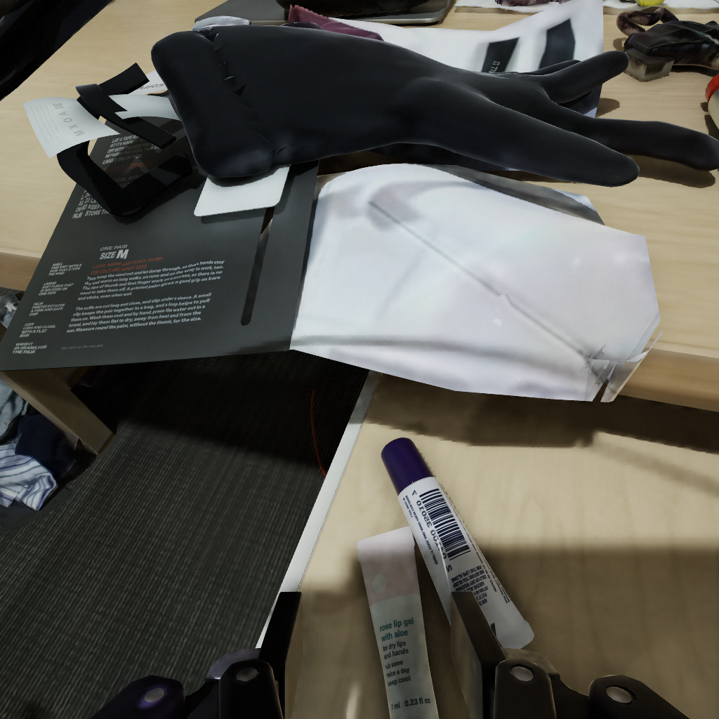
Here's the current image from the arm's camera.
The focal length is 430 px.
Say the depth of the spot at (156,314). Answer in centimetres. Close to 16.0 centimetres.
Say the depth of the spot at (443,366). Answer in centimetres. Close to 13.6 centimetres.
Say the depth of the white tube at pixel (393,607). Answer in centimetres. Close to 15.0 centimetres.
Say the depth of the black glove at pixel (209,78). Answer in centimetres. Close to 18.0 centimetres.
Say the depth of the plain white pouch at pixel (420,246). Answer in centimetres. Close to 14.5 centimetres.
